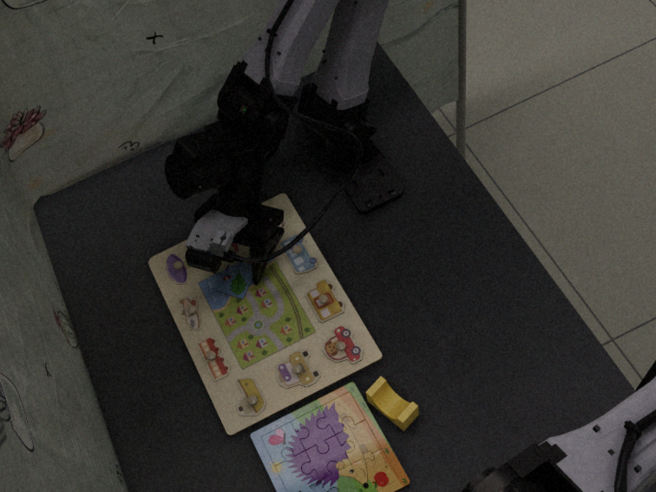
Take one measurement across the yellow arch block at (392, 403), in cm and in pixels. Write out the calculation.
Real size ≈ 6.4 cm
Edges: (371, 385), (413, 420)
Size in the image = √((413 − 371)² + (420 − 385)²) = 55 px
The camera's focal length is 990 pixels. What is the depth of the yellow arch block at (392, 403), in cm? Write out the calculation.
Depth = focal length × real size ÷ size in the image = 990 × 6.4 ÷ 55 = 115.2 cm
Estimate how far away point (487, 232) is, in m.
1.31
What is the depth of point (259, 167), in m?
1.22
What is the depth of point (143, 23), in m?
1.30
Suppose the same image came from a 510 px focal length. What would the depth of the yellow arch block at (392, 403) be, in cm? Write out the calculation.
Depth = focal length × real size ÷ size in the image = 510 × 6.4 ÷ 55 = 59.3 cm
